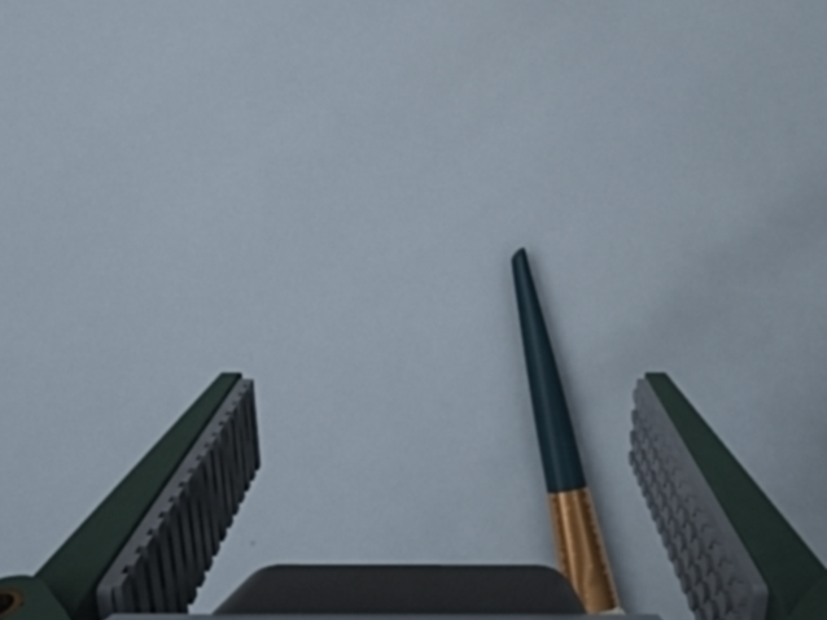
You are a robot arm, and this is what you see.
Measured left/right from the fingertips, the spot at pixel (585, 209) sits 59 millimetres right.
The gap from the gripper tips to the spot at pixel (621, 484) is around 154 millimetres.
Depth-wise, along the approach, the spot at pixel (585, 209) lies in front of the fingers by 155 millimetres.
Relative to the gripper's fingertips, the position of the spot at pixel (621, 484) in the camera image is lower.
